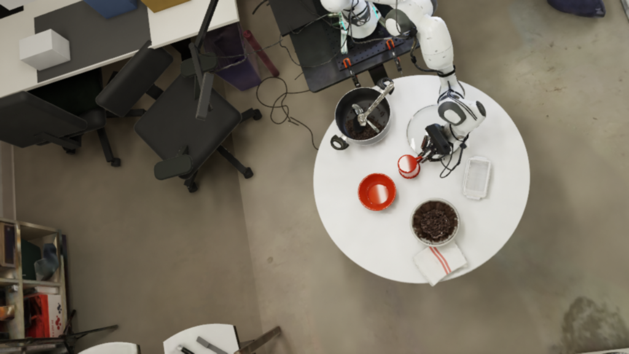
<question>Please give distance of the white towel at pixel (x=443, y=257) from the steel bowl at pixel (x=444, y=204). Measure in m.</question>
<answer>0.21 metres</answer>
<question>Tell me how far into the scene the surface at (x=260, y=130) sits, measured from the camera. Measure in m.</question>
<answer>3.47 metres</answer>
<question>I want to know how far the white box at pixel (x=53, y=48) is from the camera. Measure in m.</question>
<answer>2.92 metres</answer>
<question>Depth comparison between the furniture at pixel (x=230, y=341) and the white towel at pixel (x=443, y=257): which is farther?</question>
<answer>the furniture</answer>
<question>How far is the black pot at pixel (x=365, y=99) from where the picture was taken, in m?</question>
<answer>2.54 metres</answer>
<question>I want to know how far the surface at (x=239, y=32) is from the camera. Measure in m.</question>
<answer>3.26 metres</answer>
